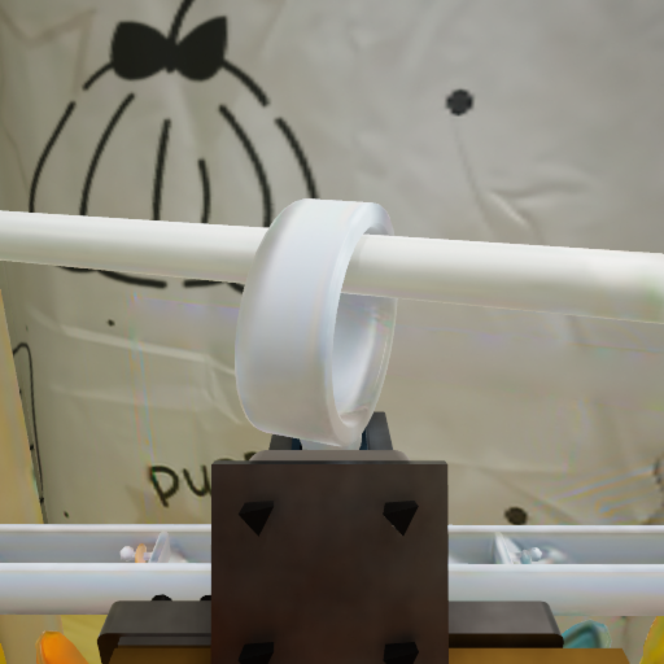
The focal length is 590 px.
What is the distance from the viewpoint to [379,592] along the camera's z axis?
0.067 metres

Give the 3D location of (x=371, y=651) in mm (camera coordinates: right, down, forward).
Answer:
(4, 36, 67)

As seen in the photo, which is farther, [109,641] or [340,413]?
[340,413]

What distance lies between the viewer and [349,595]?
6.7 centimetres

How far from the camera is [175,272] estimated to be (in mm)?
142

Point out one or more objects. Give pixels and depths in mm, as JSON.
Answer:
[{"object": "clothes rack", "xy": [620, 288], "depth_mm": 110}, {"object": "white plastic hanger", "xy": [324, 333], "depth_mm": 105}]

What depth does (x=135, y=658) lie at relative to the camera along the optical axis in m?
0.086

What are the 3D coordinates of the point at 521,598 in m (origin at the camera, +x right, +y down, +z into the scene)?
(0.051, 0.072, 0.158)

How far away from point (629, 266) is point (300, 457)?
7.4 cm

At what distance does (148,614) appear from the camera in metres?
0.092

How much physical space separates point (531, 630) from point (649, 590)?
3.56 inches

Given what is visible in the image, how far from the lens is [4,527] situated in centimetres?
17.1

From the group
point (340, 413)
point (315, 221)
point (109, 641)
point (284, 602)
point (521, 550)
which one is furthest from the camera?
point (521, 550)

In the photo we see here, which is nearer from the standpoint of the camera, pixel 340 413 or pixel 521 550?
pixel 340 413

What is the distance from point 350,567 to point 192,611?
3.9 cm

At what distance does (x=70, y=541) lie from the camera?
17.1 centimetres

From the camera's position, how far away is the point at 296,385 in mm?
109

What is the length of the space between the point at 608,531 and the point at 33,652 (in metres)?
0.208
